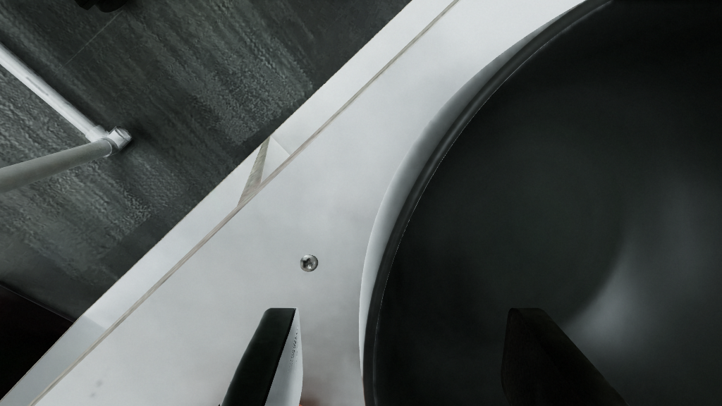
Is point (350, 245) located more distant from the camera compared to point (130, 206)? Nope
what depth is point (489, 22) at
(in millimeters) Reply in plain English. From the lens, point (489, 22) is about 133 millimetres away.
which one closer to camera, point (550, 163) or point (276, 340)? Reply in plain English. In this photo, of point (550, 163) and point (276, 340), the one closer to the camera is point (276, 340).
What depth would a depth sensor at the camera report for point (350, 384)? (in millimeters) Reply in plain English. Seen from the camera, point (350, 384) lies at a depth of 159 millimetres.
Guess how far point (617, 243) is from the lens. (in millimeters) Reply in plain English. The camera sees point (617, 243) at a depth of 167 millimetres.
